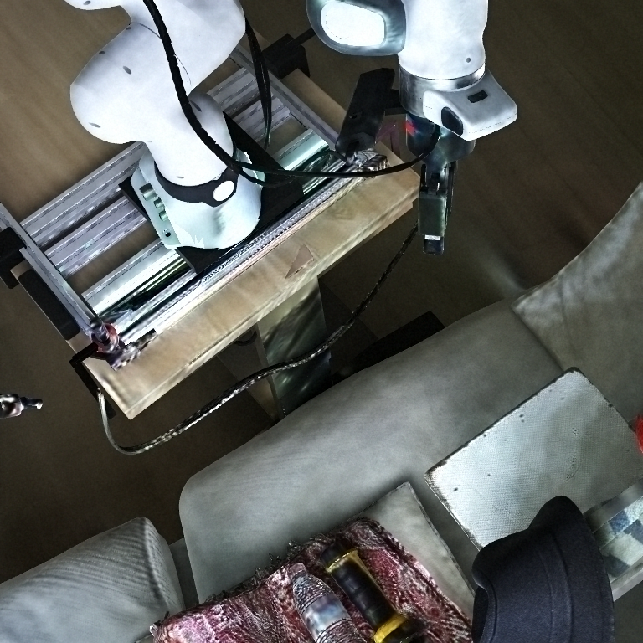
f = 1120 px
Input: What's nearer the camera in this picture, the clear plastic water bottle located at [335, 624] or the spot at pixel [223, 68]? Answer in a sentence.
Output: The closer one is the clear plastic water bottle located at [335, 624].
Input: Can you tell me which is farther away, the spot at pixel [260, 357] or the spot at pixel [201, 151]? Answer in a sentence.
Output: The more distant is the spot at pixel [260, 357].
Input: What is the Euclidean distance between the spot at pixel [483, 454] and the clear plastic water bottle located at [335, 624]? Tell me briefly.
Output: Close to 1.1 ft.
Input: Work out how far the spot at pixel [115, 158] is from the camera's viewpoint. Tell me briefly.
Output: About 5.9 ft.
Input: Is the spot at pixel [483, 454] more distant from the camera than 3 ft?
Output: Yes
